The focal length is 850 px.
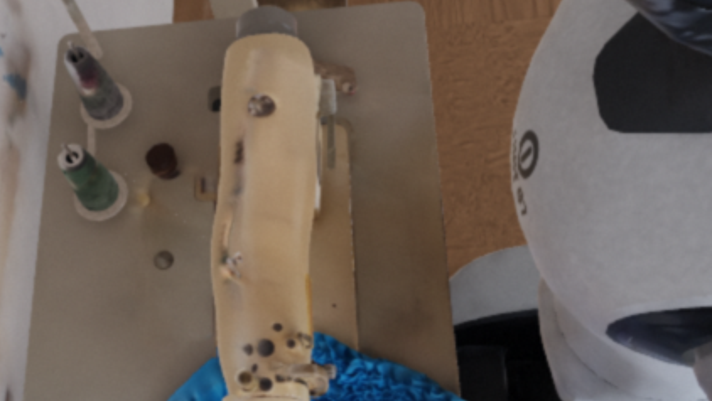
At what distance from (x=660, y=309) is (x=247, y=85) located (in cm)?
53.8

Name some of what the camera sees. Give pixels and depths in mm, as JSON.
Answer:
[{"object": "green thread cone", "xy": [86, 176], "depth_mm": 1043}, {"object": "grey thread cone", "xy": [91, 85], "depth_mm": 1103}, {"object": "cream sewing machine", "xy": [257, 204], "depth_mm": 897}]

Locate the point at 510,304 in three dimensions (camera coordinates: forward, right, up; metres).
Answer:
(1.516, 0.266, -0.182)

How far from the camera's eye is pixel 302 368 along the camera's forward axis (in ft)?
2.61

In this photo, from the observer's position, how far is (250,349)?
82.4 cm

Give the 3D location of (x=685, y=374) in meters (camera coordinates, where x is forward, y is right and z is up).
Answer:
(0.786, 0.289, -0.156)

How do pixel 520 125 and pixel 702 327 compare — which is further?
pixel 520 125

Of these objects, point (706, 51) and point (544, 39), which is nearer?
point (706, 51)

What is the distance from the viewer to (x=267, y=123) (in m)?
0.92

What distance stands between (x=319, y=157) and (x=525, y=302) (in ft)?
1.83

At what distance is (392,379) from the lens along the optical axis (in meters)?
1.02

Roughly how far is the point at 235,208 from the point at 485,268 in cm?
76.5

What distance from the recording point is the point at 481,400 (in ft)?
5.15

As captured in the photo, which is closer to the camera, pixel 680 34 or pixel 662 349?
pixel 680 34

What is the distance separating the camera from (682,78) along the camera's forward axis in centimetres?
53.2

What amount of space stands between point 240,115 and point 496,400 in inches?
34.34

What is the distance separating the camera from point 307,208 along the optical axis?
92.0 centimetres

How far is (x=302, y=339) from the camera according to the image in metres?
0.85
